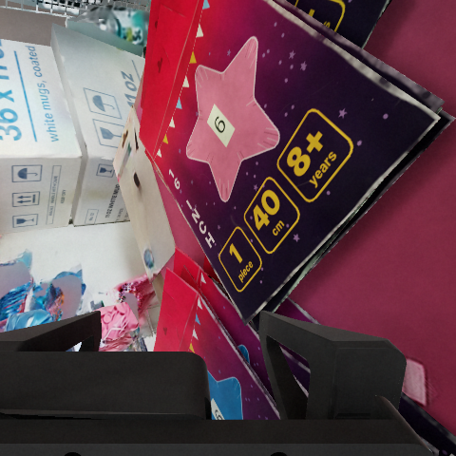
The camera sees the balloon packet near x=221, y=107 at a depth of 23.8 cm.
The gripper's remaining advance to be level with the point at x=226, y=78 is 9.4 cm.
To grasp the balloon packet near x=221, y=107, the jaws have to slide right.
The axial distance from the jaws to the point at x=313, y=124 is 2.7 cm.
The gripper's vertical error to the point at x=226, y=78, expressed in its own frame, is 13.2 cm up.
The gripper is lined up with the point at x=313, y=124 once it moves 6.9 cm to the right and 9.8 cm up.
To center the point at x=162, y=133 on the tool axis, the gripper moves 1.8 cm to the left and 9.9 cm up.
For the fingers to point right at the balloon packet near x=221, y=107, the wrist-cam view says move up.
